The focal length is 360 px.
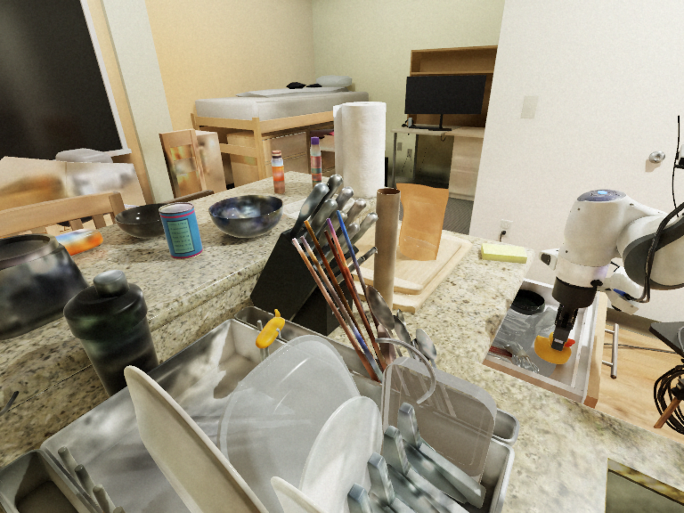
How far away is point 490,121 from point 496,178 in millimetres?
330

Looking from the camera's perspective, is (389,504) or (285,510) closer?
(285,510)

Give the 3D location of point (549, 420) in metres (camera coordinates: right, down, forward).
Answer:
(0.314, 0.249, 0.544)

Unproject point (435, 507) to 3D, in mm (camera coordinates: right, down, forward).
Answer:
(104, 279, 399)

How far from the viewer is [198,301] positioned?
26.99 inches

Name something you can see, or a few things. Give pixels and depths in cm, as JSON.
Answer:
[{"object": "black container", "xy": [105, 322], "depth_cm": 46.2}, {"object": "yellow duck toy", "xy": [541, 346], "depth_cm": 82.1}, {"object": "plate", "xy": [216, 485], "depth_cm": 20.6}, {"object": "dark bowl", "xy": [254, 221], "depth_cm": 84.2}, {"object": "blue container", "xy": [175, 228], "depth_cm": 76.2}]

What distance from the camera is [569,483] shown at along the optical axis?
0.46 metres

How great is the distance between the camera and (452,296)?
85.3cm

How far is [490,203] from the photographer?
2.23 m

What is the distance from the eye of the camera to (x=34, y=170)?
1.34 meters

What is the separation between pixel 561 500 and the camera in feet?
1.45

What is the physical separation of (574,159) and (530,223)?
16.14 inches

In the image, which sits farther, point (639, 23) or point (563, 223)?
point (563, 223)

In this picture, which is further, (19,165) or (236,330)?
(19,165)

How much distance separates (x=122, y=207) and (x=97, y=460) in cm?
76.4

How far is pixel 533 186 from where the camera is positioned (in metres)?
2.05

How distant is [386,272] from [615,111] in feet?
5.71

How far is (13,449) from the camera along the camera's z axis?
503 millimetres
